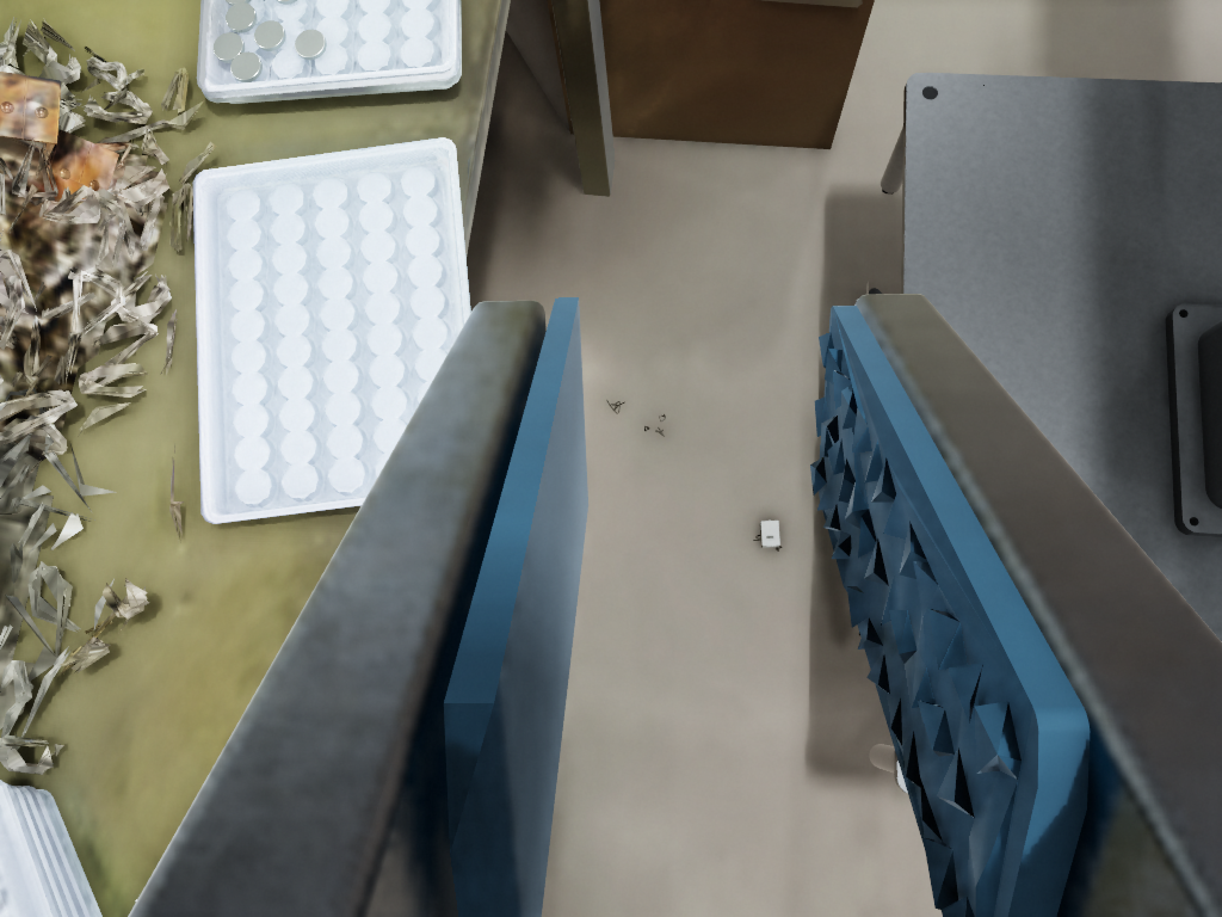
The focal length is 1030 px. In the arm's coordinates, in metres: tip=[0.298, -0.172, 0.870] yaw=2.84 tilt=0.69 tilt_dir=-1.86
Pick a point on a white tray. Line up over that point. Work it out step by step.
White tray: pixel (359, 87)
Spot straight below the gripper: (671, 672)
Gap right in the picture ~ -0.113 m
Gap up in the picture ~ 0.191 m
Picture right, in the arm's axes = (cos(yaw), sin(yaw)) = (cos(2.84), sin(2.84)) = (-0.955, 0.297)
Picture up, in the arm's axes = (-sin(yaw), cos(yaw)) = (-0.297, -0.955)
Move = gap right * picture right + gap up * picture up = -0.113 * (-0.955, 0.297) + 0.191 * (-0.297, -0.955) = (0.051, -0.216) m
Goal = tip + move = (0.298, -0.172) + (0.051, -0.216) = (0.349, -0.388) m
Length of the move = sqrt(0.051**2 + (-0.216)**2) = 0.222 m
Already lined up (within 0.02 m)? 0.222 >= 0.02, so no
